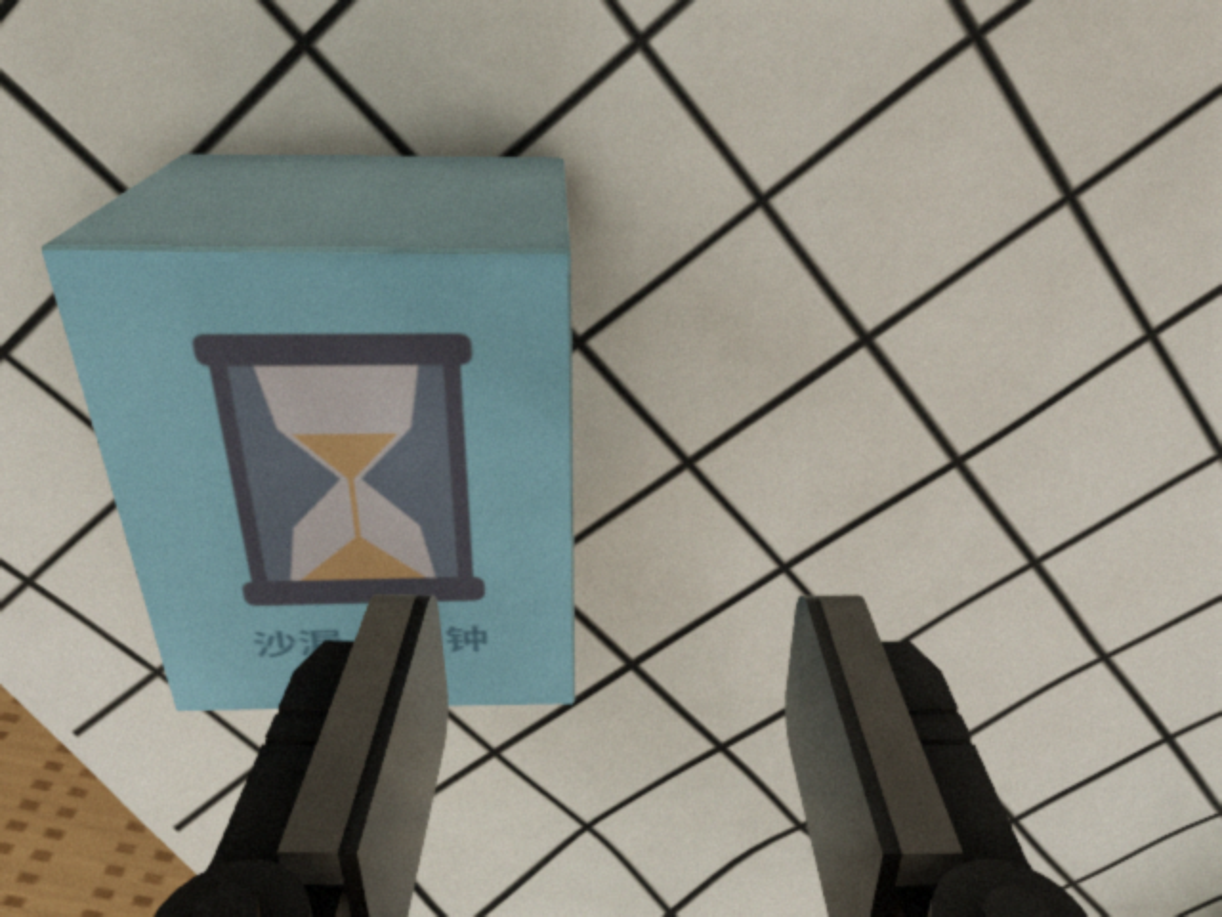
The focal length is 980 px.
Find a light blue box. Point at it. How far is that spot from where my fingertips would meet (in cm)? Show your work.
Where the fingertips would meet: pixel (617, 683), depth ≈ 11.3 cm
Light blue box: pixel (422, 417), depth ≈ 14.6 cm
Ahead = object depth − fingertip depth = 14.6 − 11.3 = 3.3 cm
Right of the fingertips ≈ -2.9 cm
Down from the fingertips ≈ -3.2 cm
Distance = √(ahead² + right² + down²) = √(3.3² + (-2.9)² + (-3.2)²) = 5.4 cm
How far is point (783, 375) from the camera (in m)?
0.210
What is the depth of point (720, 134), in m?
0.186
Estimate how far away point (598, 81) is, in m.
0.180
